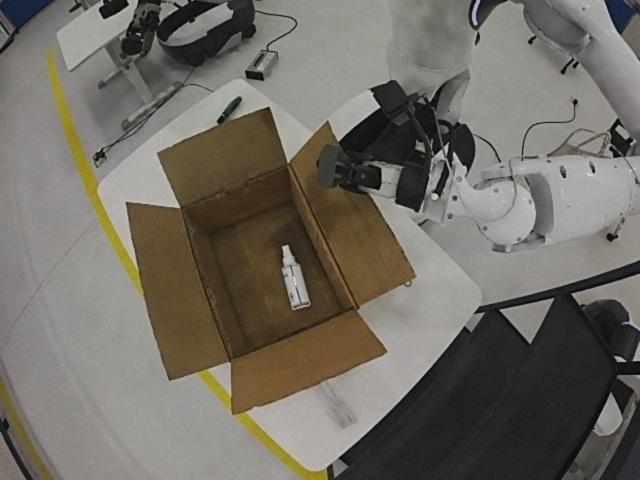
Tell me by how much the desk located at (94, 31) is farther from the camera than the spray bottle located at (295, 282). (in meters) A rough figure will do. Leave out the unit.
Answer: 0.42
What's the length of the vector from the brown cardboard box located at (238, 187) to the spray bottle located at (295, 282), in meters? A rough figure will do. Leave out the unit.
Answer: 0.22
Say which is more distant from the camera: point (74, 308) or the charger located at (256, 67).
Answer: charger located at (256, 67)
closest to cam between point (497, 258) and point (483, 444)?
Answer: point (483, 444)
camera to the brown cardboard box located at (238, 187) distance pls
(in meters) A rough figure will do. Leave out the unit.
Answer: 0.55
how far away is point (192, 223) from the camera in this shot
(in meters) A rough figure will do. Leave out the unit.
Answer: 0.54
